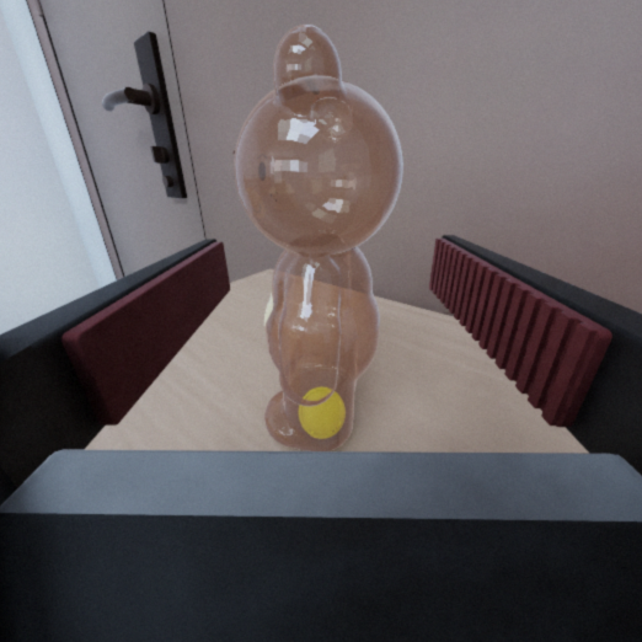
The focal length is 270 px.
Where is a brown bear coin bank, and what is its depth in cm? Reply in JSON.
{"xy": [317, 126], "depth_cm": 8.4}
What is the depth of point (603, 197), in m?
0.204
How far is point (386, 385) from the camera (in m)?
0.193
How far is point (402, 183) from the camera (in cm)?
29.2
